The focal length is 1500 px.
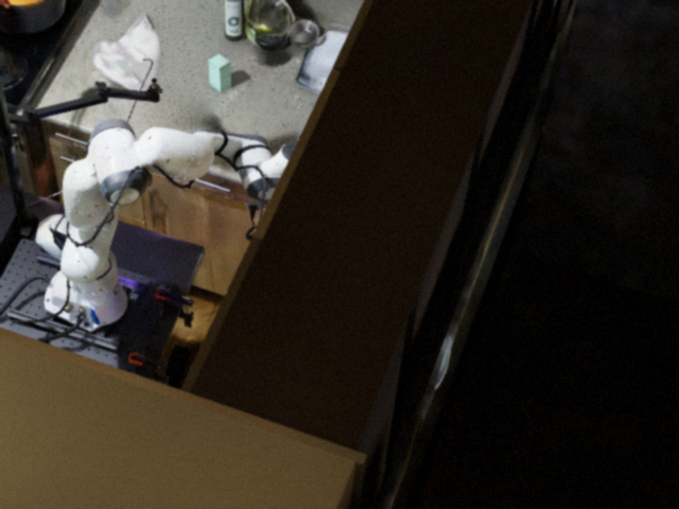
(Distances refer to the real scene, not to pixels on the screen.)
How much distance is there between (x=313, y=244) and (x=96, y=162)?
1.11 metres

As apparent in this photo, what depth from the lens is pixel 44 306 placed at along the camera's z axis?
4.12 metres

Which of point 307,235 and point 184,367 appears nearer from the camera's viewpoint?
point 307,235

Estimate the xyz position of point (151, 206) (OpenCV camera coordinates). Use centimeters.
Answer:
(-57.6, -14.8, 458.4)

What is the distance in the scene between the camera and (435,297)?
2.98m

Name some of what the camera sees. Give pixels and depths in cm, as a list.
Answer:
- green box (223,81): 442.6 cm
- glass kettle (271,32): 450.2 cm
- glass bottle (238,30): 452.4 cm

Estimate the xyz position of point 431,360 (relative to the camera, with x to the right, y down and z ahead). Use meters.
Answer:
(0.203, 0.234, 3.321)

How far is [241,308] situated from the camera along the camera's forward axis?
8.189 feet

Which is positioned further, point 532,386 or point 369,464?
point 532,386

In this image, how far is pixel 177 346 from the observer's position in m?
4.87

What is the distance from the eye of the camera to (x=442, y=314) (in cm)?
338.5

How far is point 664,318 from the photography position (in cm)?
511.8

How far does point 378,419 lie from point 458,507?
85.36 inches

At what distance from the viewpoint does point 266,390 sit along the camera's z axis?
2.42 m

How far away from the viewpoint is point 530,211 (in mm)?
5027

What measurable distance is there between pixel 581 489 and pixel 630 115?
1.20m

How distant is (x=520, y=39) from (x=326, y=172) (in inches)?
23.72

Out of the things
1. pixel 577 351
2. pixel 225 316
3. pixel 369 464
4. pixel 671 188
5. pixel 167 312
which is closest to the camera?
pixel 225 316
